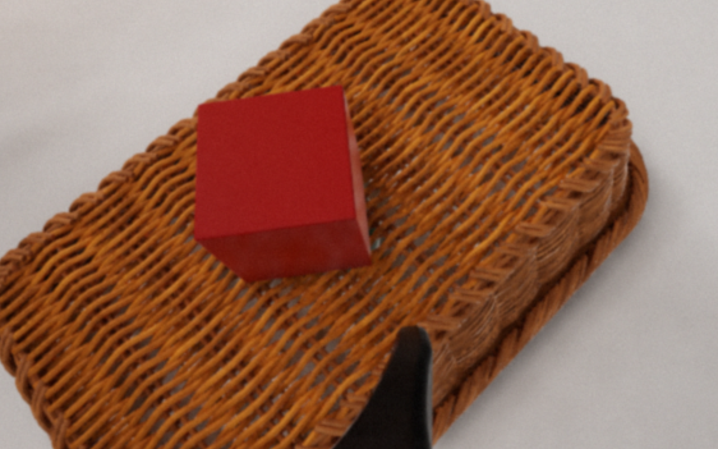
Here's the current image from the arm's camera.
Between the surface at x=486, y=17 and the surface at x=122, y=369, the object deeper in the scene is the surface at x=486, y=17.
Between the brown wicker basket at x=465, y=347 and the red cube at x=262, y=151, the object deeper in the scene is the brown wicker basket.
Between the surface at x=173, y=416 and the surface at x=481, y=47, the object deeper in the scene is the surface at x=481, y=47.
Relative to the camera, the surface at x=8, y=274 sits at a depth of 212 millimeters.
